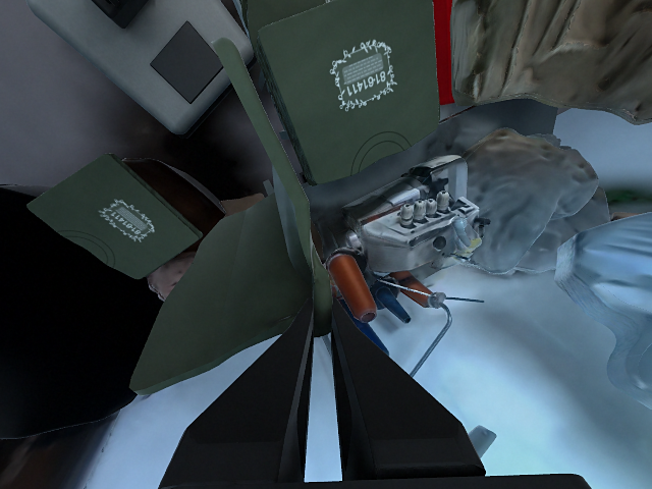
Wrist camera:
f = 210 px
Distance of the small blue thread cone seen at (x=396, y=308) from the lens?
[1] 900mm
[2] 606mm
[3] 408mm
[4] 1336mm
[2] 606mm
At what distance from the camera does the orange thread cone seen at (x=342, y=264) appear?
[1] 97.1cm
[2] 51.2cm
[2] 51.2cm
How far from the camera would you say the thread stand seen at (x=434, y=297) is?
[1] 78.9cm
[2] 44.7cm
[2] 44.7cm
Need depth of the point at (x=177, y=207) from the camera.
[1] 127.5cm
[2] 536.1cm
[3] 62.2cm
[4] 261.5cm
[3] 62.2cm
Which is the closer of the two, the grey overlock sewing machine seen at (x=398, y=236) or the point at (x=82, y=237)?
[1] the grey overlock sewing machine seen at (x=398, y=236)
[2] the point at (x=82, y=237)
[1] the grey overlock sewing machine seen at (x=398, y=236)
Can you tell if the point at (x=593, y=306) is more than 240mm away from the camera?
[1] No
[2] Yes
[2] Yes
